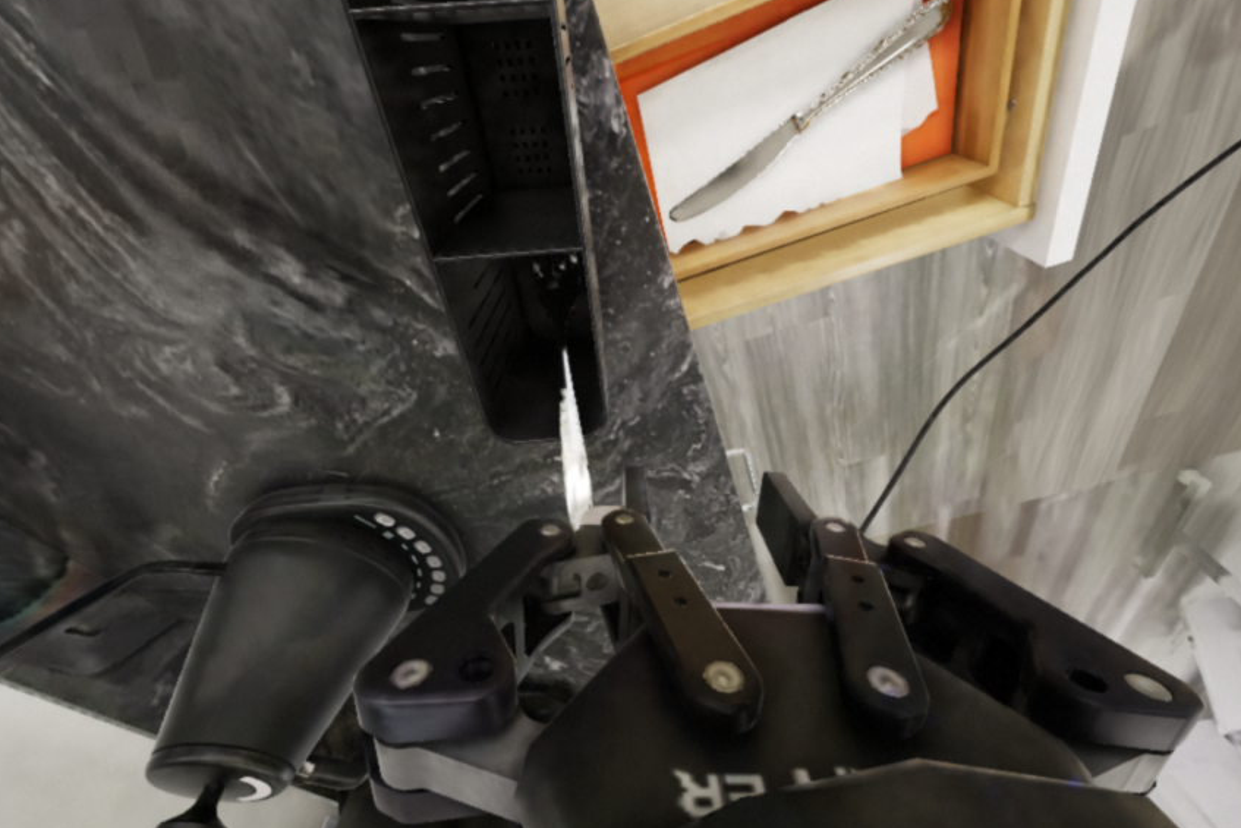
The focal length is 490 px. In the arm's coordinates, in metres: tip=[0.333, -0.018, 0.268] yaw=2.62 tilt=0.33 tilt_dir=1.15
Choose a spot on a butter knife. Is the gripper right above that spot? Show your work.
Butter knife: pixel (746, 170)
Going straight down, the gripper lands at: (661, 287)
Gap right in the picture ≈ 0.075 m
Gap up in the picture ≈ 0.046 m
Picture right, in the arm's axes = (cos(yaw), sin(yaw)) = (cos(2.62), sin(2.62)) = (-0.867, 0.498)
Picture up, in the arm's axes = (-sin(yaw), cos(yaw)) = (-0.498, -0.867)
Move = gap right × picture right + gap up × picture up = 0.075 × (-0.867, 0.498) + 0.046 × (-0.498, -0.867) = (-0.088, -0.003) m
Target = tip + move = (0.333, -0.018) + (-0.088, -0.003) = (0.245, -0.021) m
Distance to move = √((-0.088)² + (-0.003)²) = 0.088 m
Lined up (within 0.02 m)? 0.088 ≥ 0.02, so no
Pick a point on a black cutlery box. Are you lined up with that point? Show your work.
Black cutlery box: pixel (501, 299)
Going straight down, the gripper lands at: (661, 287)
Gap right in the picture ≈ -0.094 m
Gap up in the picture ≈ 0.005 m (measured in the arm's xy plane; from this camera angle, the point appears below the landing spot)
Picture right, in the arm's axes = (cos(yaw), sin(yaw)) = (cos(2.62), sin(2.62)) = (-0.867, 0.498)
Picture up, in the arm's axes = (-sin(yaw), cos(yaw)) = (-0.498, -0.867)
Move = gap right × picture right + gap up × picture up = -0.094 × (-0.867, 0.498) + 0.005 × (-0.498, -0.867) = (0.079, -0.051) m
Target = tip + move = (0.333, -0.018) + (0.079, -0.051) = (0.412, -0.069) m
Distance to move = √(0.079² + (-0.051)²) = 0.094 m
Lined up (within 0.02 m)? 0.094 ≥ 0.02, so no
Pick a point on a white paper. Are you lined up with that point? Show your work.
White paper: pixel (840, 147)
Going straight down, the gripper lands at: (661, 287)
Gap right in the picture ≈ 0.148 m
Gap up in the picture ≈ 0.066 m
Picture right, in the arm's axes = (cos(yaw), sin(yaw)) = (cos(2.62), sin(2.62)) = (-0.867, 0.498)
Picture up, in the arm's axes = (-sin(yaw), cos(yaw)) = (-0.498, -0.867)
Move = gap right × picture right + gap up × picture up = 0.148 × (-0.867, 0.498) + 0.066 × (-0.498, -0.867) = (-0.161, 0.016) m
Target = tip + move = (0.333, -0.018) + (-0.161, 0.016) = (0.172, -0.002) m
Distance to move = √((-0.161)² + 0.016²) = 0.162 m
Lined up (within 0.02 m)? 0.162 ≥ 0.02, so no
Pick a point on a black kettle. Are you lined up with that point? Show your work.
Black kettle: pixel (290, 625)
Going straight down, the gripper lands at: (661, 287)
Gap right in the picture ≈ -0.251 m
Gap up in the picture ≈ -0.207 m
Picture right, in the arm's axes = (cos(yaw), sin(yaw)) = (cos(2.62), sin(2.62)) = (-0.867, 0.498)
Picture up, in the arm's axes = (-sin(yaw), cos(yaw)) = (-0.498, -0.867)
Move = gap right × picture right + gap up × picture up = -0.251 × (-0.867, 0.498) + (-0.207) × (-0.498, -0.867) = (0.321, 0.054) m
Target = tip + move = (0.333, -0.018) + (0.321, 0.054) = (0.654, 0.036) m
Distance to move = √(0.321² + 0.054²) = 0.326 m
Lined up (within 0.02 m)? 0.326 ≥ 0.02, so no
